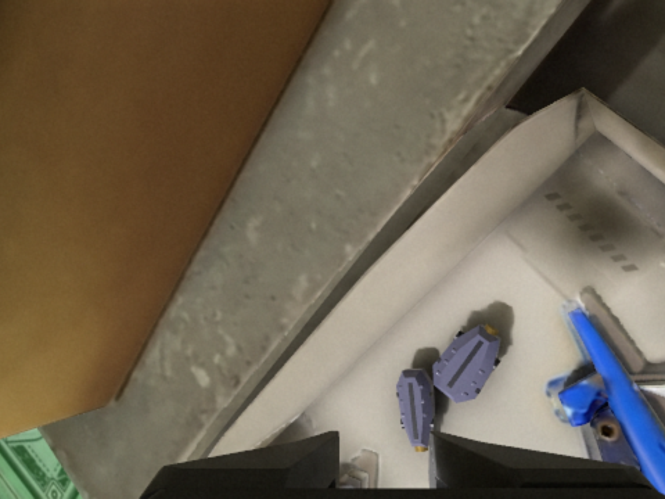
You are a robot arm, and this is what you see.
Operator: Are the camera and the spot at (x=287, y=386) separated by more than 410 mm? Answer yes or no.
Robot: No
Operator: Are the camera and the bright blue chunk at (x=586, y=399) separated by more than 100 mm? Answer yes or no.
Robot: Yes
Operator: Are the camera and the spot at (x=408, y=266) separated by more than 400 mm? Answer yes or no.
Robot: No
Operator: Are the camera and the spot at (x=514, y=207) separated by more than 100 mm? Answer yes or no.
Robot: Yes
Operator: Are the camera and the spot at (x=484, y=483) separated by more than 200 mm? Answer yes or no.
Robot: No
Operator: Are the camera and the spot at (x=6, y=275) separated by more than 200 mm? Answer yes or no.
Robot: No
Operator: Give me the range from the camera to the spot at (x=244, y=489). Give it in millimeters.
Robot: 71 mm
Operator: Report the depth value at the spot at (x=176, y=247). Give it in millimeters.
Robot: 205 mm
